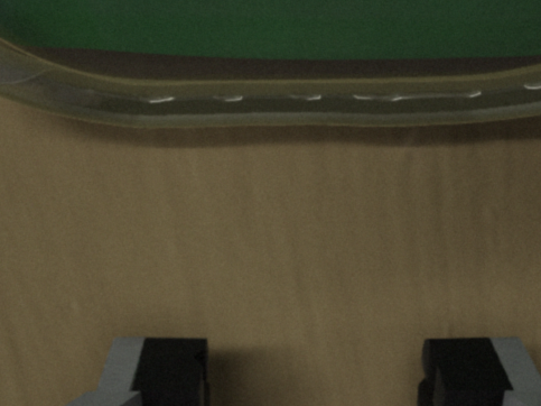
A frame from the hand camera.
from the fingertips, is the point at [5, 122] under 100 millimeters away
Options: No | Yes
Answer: Yes
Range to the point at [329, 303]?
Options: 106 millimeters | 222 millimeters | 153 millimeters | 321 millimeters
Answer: 153 millimeters
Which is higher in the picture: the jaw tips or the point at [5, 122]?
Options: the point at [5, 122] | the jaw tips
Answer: the point at [5, 122]
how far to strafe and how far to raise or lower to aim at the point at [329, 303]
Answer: right by 4 millimeters, then up by 0 millimeters
